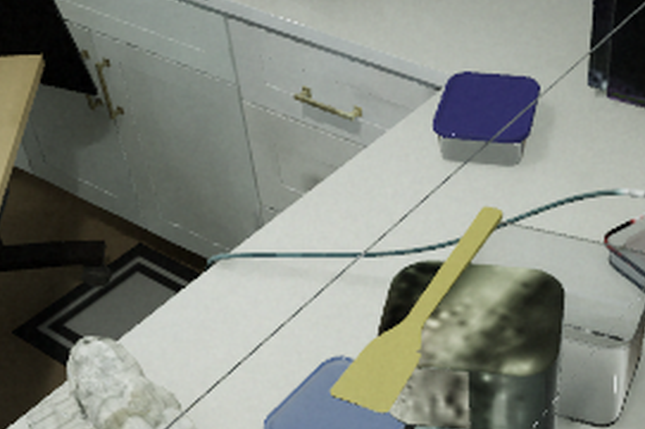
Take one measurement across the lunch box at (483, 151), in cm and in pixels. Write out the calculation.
True size ≈ 12.5 cm
Endpoints: (440, 149), (523, 154)
Apparent size = √((523 - 440)² + (154 - 149)²) = 83 px
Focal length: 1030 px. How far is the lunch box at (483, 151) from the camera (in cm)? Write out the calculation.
Distance = focal length × true size / apparent size = 1030 × 12.5 / 83 = 155.1 cm
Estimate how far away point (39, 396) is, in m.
2.49
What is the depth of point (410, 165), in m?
1.58
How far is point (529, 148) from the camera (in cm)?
160.4
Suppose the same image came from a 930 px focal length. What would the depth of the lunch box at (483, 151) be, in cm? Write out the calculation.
Distance = focal length × true size / apparent size = 930 × 12.5 / 83 = 140.1 cm
